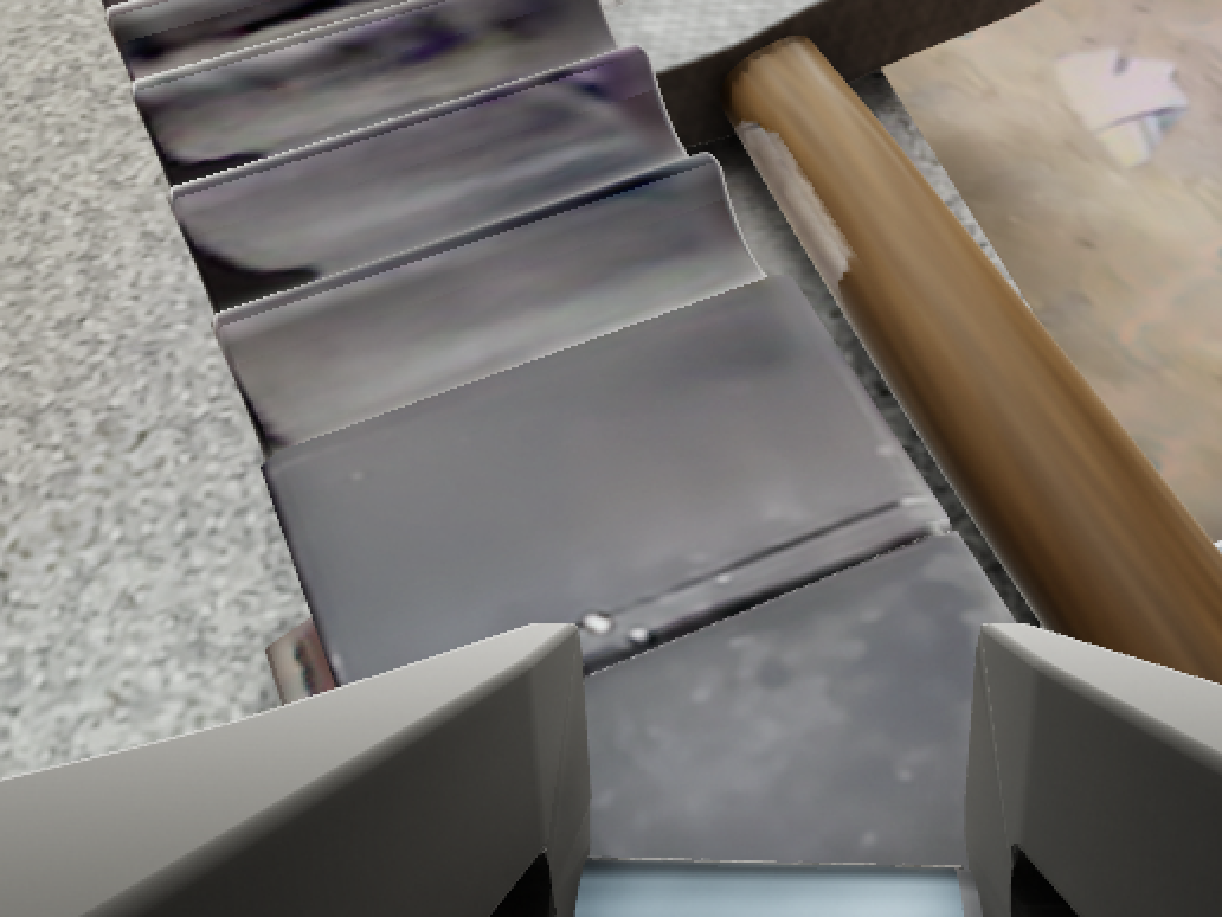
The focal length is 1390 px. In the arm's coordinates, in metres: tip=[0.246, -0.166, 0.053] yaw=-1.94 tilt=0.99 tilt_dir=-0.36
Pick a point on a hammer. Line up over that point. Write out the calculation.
Hammer: at (1066, 531)
Spot straight below the gripper: (777, 901)
Error right in the picture ≈ 0.049 m
Error up in the picture ≈ 0.095 m
Picture right, in the arm's axes = (cos(yaw), sin(yaw)) = (cos(-1.94), sin(-1.94)) = (-0.361, -0.933)
Picture up, in the arm's axes = (-sin(yaw), cos(yaw)) = (0.933, -0.361)
Move = error right · picture right + error up · picture up = 0.049 · (-0.361, -0.933) + 0.095 · (0.933, -0.361) = (0.071, -0.080) m
New position = tip + move = (0.246, -0.166) + (0.071, -0.080) = (0.317, -0.246) m
Distance to move = √(0.071² + (-0.080)²) = 0.107 m
Lined up to begin with (within 0.02 m)? 0.107 ≥ 0.02, so no
